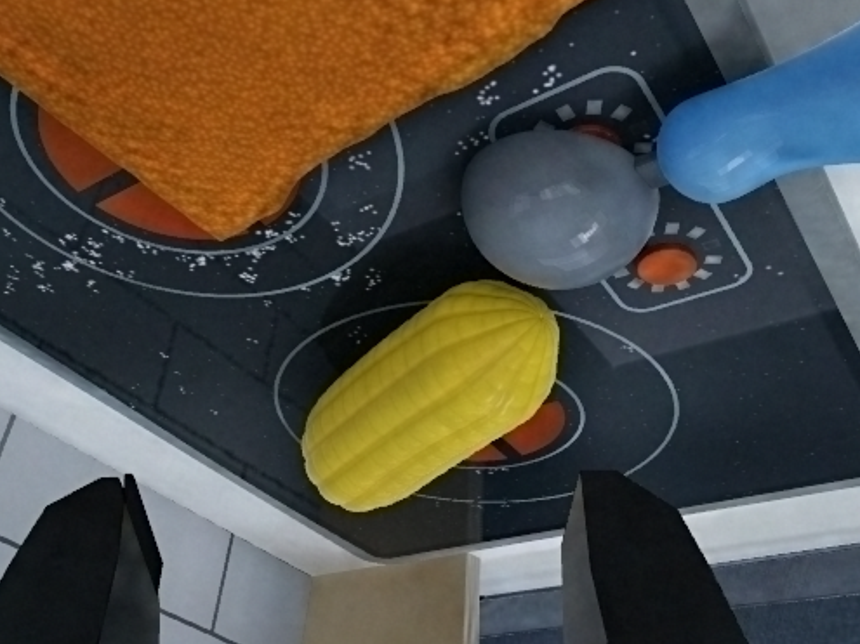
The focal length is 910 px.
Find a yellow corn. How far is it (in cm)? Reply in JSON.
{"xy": [372, 445], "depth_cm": 20.1}
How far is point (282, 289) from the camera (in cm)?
20.6
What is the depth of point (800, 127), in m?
0.13
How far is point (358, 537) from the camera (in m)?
0.32
